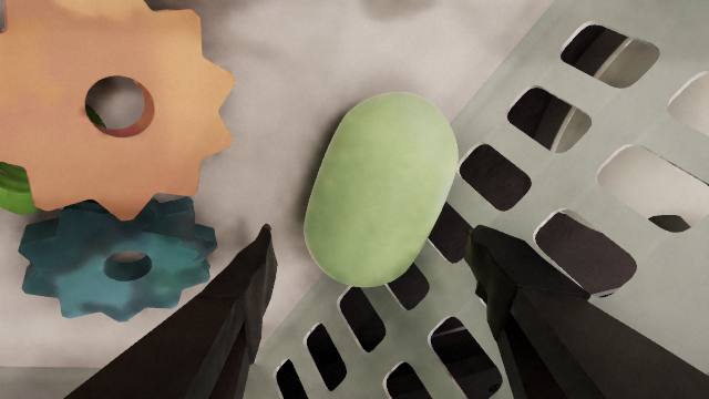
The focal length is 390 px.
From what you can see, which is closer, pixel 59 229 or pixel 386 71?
pixel 59 229

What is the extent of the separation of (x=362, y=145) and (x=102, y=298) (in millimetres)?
97

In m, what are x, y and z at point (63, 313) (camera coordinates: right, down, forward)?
(-0.091, 0.035, 0.121)

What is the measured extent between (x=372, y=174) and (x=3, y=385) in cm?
14.1

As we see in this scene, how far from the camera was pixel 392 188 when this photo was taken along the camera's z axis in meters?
0.105

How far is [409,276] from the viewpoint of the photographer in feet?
0.723

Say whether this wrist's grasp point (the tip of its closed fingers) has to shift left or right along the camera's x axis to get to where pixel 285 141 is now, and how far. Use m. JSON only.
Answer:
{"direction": "left", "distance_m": 0.027}

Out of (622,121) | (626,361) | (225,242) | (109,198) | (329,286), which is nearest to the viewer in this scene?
(626,361)

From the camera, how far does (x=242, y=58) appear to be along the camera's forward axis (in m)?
0.105

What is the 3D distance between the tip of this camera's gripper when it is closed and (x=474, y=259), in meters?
0.029

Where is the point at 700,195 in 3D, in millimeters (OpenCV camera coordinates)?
(136, -2, 152)

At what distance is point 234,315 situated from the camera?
3.12 inches

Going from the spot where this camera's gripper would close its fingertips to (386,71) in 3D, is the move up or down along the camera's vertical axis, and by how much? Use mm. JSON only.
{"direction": "up", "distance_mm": 53}

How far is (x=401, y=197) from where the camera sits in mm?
106

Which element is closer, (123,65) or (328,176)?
(123,65)

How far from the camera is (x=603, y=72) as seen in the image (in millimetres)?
159

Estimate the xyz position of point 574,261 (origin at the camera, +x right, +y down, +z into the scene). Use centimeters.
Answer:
(17.7, 4.9, 31.1)

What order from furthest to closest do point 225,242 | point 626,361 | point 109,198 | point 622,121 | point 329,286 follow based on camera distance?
point 329,286
point 225,242
point 622,121
point 109,198
point 626,361

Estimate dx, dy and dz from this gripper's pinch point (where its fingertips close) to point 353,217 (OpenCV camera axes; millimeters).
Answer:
(-5, -6, 1)

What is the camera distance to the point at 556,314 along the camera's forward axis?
0.074m

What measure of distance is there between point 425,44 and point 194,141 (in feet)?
0.259

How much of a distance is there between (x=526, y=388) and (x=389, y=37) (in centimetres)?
10.1

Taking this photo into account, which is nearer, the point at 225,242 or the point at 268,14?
the point at 268,14

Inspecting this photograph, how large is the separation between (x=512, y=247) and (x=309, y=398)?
4.56 inches

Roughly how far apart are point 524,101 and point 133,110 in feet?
0.497

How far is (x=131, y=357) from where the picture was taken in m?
0.065

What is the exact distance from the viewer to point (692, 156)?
0.101 m
